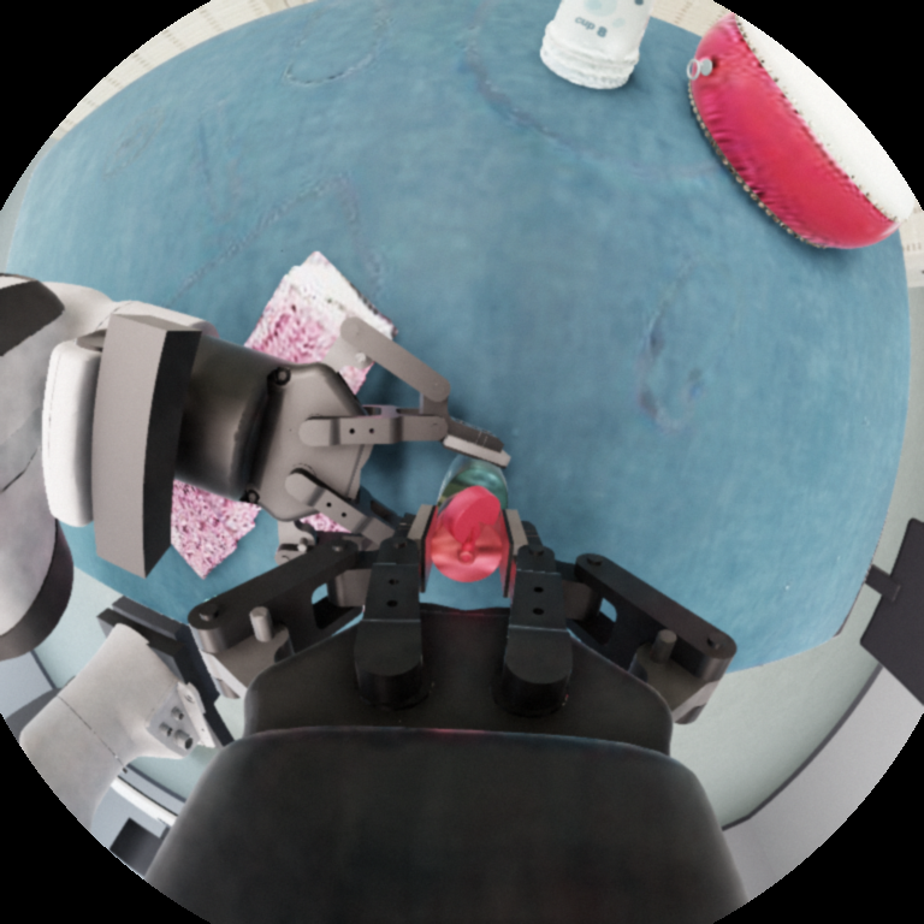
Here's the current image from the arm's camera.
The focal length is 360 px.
Input: How far must the end effector travel sideways and vertically to aim directly at the white cup near (556, 66)? (Unit: cm)
Output: 6.8 to the right, 32.8 up
Input: How far from the tips of my gripper is the pink mottled strip near (329, 292)? (Unit: cm) Just the number.
Output: 17.7
